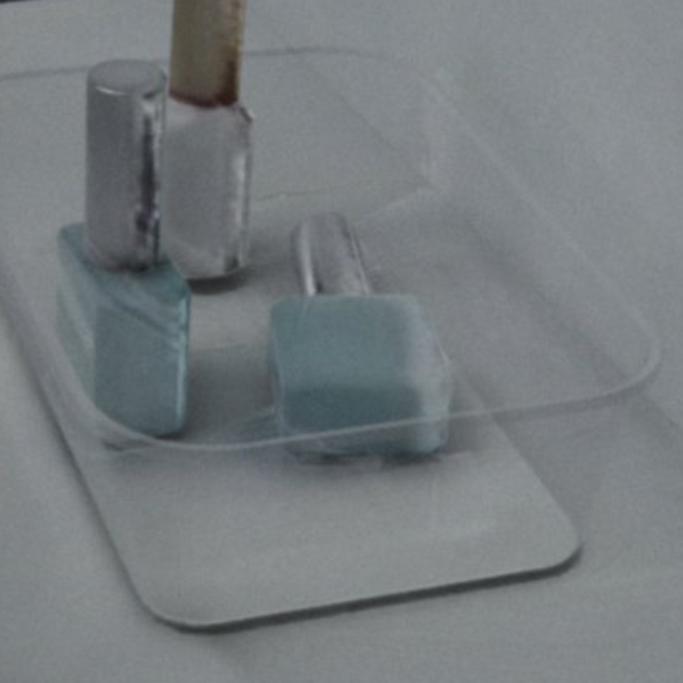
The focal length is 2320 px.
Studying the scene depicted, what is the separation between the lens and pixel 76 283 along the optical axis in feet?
1.493

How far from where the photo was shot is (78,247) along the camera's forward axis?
0.458 metres

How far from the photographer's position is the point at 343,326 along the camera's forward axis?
468 millimetres

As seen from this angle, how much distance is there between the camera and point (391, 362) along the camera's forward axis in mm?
458

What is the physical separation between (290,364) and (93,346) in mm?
39

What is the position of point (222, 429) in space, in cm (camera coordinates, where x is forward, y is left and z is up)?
(46.9, 2.4, -1.8)

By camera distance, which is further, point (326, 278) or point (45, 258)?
point (45, 258)

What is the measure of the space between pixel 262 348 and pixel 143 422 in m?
0.046

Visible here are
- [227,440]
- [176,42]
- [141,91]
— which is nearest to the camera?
[141,91]

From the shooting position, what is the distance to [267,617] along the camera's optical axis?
420 millimetres

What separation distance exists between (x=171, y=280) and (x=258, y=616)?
0.233 feet

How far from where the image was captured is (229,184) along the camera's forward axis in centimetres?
50.5

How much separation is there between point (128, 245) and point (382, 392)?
0.057 metres

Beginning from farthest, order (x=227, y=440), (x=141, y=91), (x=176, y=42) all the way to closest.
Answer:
(x=176, y=42) → (x=227, y=440) → (x=141, y=91)

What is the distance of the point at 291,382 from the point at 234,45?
0.285 feet

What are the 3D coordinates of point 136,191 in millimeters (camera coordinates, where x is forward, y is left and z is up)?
(441, 39, 29)

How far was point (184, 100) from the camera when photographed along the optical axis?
501 mm

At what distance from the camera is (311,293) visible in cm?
49.0

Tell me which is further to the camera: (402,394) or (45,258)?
(45,258)

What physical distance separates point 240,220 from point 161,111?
78 mm

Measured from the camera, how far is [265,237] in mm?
539

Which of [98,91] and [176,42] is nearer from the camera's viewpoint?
[98,91]

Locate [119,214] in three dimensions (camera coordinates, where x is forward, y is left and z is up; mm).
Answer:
(443, 43, 24)
